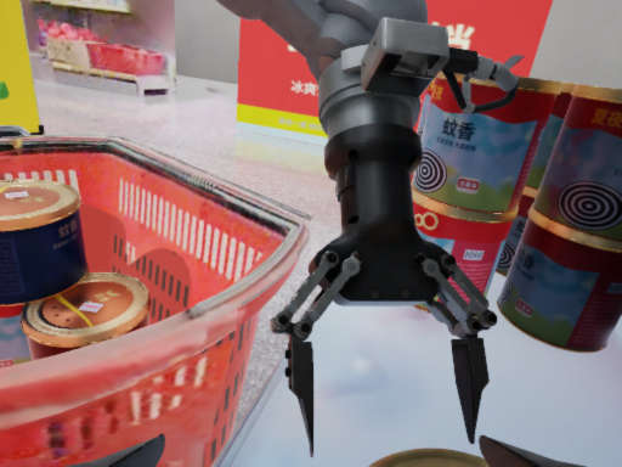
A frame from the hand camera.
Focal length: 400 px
Between point (334,17) and point (95,337), the greater distance from the camera belongs to point (95,337).
As the crow flies, point (334,17) to point (95,337) is three hundred ninety-one millimetres.
Measured point to point, point (305,37) and point (462,185) are two hundred forty-seven millimetres apart.
The segment joining point (397,88) and point (18,408) has a length of two hundred seventy-seven millimetres.
In camera coordinates, point (462,185) has a depth of four hundred forty-nine millimetres.
Point (397,88) is at a depth of two hundred fifty-two millimetres.
